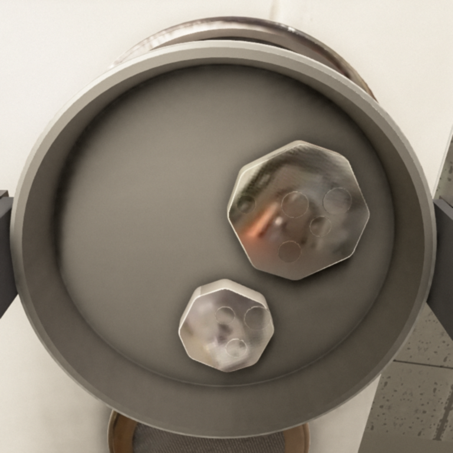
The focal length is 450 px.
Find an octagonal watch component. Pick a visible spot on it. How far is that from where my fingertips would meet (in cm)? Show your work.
Where the fingertips would meet: pixel (224, 234), depth ≈ 8.0 cm
Octagonal watch component: pixel (313, 210), depth ≈ 7.7 cm
Forward = object depth - fingertip depth = 7.7 - 8.0 = -0.3 cm
Right of the fingertips ≈ 1.5 cm
Down from the fingertips ≈ -0.4 cm
Total distance = √(forward² + right² + down²) = √((-0.3)² + 1.5² + (-0.4)²) = 1.6 cm
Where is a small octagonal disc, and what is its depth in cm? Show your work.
Position in the image: (217, 338)
Opposite edges: (185, 308), (267, 343)
Apparent size = √((267 - 185)² + (343 - 308)²) = 89 px
Physical size ≈ 1.7 cm
Depth = focal length × physical size / apparent size = 450 × 1.7 / 89 = 8.6 cm
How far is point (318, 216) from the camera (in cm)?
7.7
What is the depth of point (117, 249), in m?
0.085
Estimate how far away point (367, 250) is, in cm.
8.5
